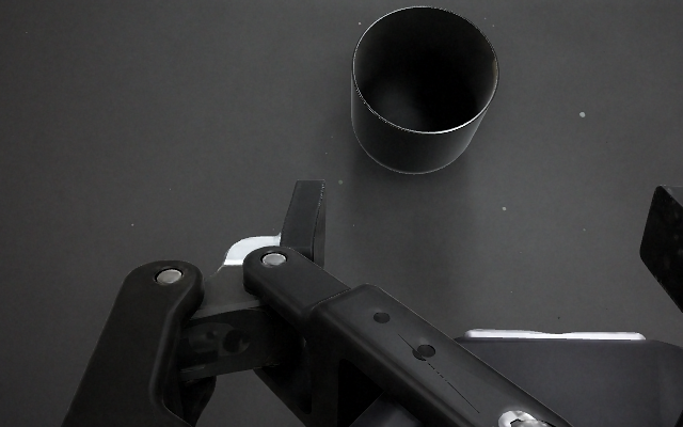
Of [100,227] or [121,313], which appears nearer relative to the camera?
[121,313]

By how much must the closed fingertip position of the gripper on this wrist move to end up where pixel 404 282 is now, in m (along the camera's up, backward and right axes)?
(-0.034, -0.077, -0.012)

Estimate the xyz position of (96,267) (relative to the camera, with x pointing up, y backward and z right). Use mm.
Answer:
(-22, -248, -101)

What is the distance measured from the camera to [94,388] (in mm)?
84

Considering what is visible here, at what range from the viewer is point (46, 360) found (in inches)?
9.31

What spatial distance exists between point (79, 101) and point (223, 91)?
0.065 metres

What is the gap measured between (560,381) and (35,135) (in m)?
0.253

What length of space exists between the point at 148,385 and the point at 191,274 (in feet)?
0.092

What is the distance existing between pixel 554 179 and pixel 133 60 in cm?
19.8

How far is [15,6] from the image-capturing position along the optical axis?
0.947 feet

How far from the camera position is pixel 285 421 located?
23.0cm

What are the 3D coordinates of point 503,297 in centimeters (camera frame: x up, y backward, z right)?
(-3.4, -24.5, 6.6)

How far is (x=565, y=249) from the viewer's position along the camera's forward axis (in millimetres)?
252

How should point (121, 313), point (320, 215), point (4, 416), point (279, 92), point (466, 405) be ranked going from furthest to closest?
point (279, 92)
point (4, 416)
point (320, 215)
point (121, 313)
point (466, 405)

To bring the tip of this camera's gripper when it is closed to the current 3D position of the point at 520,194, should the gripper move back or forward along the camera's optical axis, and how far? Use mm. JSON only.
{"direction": "forward", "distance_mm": 89}

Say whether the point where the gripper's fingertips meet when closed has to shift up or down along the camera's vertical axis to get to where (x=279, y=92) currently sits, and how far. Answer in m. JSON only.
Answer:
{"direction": "up", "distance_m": 0.049}

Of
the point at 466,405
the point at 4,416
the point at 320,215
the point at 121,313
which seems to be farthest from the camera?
the point at 4,416

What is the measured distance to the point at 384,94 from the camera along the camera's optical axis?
26.7 cm

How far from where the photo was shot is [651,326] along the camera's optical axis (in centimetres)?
24.2

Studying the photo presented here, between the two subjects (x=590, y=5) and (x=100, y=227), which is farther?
(x=590, y=5)

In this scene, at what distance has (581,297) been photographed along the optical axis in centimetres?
24.6

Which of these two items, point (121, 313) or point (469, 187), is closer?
point (121, 313)

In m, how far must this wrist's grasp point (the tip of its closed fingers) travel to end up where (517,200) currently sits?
0.096

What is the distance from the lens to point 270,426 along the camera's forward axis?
0.229 m

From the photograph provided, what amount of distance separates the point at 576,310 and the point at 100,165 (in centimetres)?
21.0

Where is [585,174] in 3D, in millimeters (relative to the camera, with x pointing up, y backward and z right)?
(17, -263, 107)
